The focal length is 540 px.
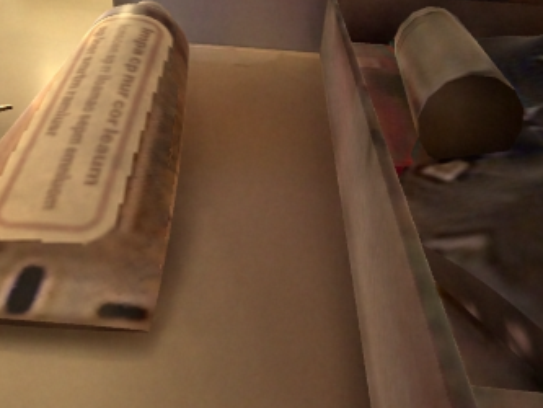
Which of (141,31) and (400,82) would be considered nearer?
(141,31)

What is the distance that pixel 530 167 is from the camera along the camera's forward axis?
3.82 inches

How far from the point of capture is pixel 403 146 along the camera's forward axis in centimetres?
11.7

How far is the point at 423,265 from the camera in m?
0.06

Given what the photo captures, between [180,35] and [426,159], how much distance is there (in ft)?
0.23

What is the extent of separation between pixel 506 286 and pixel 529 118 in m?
0.06

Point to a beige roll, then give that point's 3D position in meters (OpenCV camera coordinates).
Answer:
[449, 57], at (0.036, -0.030, 0.112)

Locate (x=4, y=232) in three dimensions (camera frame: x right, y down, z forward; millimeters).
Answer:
(-42, 4, 82)

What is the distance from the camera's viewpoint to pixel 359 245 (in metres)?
0.08

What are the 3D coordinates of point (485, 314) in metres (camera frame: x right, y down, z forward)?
(0.030, 0.015, 0.077)

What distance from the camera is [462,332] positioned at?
7.7 cm

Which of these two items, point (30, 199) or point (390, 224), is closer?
point (390, 224)

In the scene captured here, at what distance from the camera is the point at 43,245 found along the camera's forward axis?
0.08m

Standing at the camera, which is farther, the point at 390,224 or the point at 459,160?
the point at 459,160

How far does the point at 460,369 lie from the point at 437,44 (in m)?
0.09

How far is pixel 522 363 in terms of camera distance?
7.3 cm

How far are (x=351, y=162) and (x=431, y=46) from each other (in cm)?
4.2

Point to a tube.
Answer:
(119,100)

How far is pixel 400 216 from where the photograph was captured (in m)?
0.06
